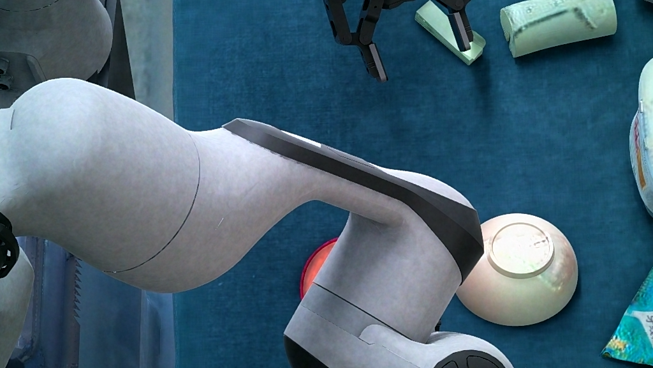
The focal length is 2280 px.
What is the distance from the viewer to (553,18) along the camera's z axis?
7.360ft

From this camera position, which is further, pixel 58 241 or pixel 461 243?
pixel 461 243

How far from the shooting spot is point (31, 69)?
2.185m

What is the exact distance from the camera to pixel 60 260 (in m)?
2.303

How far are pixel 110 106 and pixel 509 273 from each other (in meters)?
0.735

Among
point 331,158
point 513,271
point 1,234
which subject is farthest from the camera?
point 513,271

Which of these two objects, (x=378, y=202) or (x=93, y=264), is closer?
(x=93, y=264)

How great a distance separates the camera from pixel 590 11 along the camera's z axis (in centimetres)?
224.7

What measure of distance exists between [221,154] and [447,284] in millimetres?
241

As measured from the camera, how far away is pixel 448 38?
2.271m

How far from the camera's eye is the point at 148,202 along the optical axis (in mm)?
1459

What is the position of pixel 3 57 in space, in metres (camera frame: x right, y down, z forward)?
(-0.310, -0.121, 2.184)

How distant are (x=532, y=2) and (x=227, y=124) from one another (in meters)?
0.747

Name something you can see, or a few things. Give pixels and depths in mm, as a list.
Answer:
- pale green block (438,21): 2279 mm
- beige bowl (516,294): 2110 mm

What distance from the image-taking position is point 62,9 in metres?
2.149

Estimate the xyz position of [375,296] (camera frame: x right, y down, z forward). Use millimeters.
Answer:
(36, 82, 1659)

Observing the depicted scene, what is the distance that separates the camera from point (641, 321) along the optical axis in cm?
211.6

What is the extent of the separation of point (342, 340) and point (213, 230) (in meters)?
0.195
